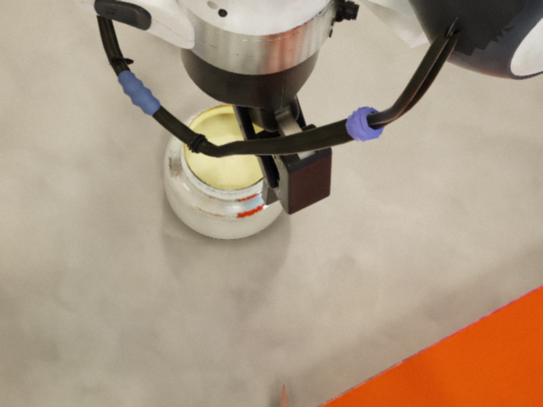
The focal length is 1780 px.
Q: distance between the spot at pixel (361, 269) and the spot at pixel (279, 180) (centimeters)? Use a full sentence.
The direct distance between the spot at pixel (361, 269) and the spot at pixel (279, 180) works out to 16.0 cm.
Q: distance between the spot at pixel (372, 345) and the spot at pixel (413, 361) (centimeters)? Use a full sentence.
The direct distance between the spot at pixel (372, 345) and the spot at pixel (413, 361) works out to 11.0 cm.
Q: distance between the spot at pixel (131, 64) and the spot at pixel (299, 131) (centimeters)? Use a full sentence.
The direct distance between the spot at pixel (131, 64) and the spot at pixel (299, 131) works out to 25.7 cm.
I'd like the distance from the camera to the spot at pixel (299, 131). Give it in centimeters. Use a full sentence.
The spot at pixel (299, 131) lies at roughly 95.2 cm from the camera.
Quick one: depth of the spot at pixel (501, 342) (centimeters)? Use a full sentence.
Measured from the camera, the spot at pixel (501, 342) is 101.6 cm away.
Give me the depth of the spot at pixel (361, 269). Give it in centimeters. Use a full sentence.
As far as I can tell, the spot at pixel (361, 269) is 113.5 cm from the camera.
